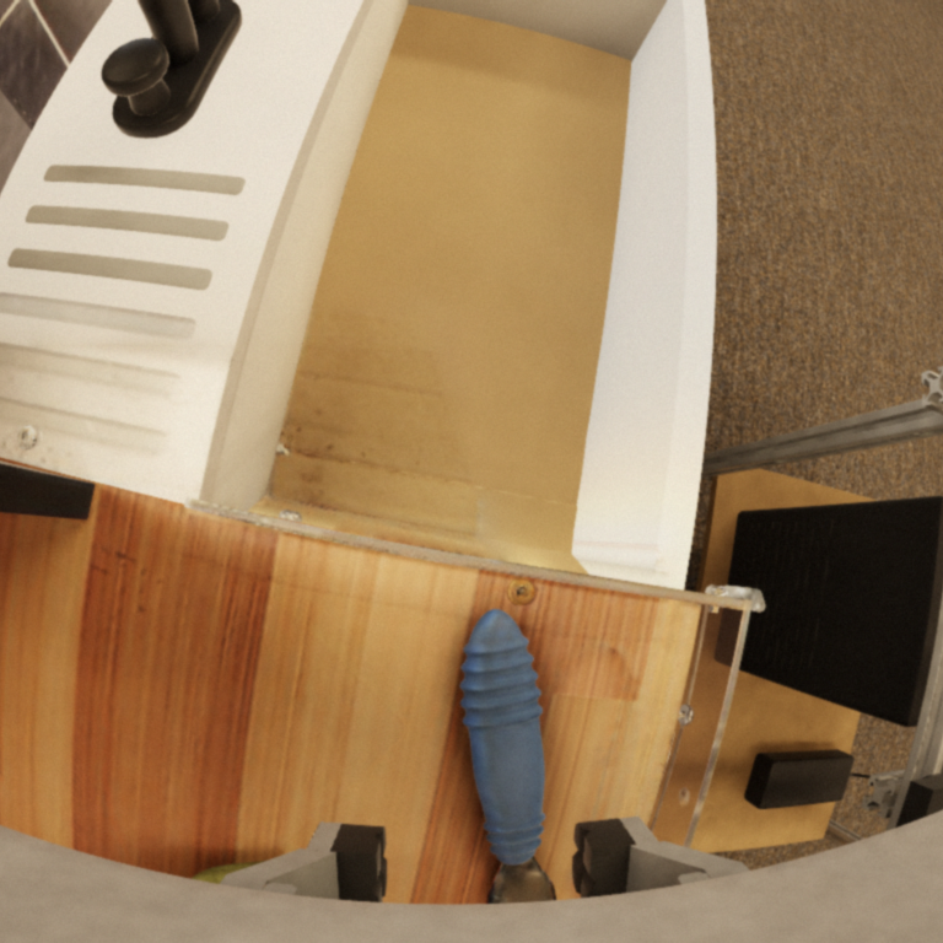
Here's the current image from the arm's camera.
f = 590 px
Up/down to aim the gripper at the point at 926,620 (camera frame):
up
the fork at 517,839 left-right relation to gripper:
right
left or right from the gripper to the point at 877,685:
right
TCP lateral offset to the point at 926,620 (inches; count right as positive):
+12.1
distance, fingertips to the point at 360,637 (inches):
2.8
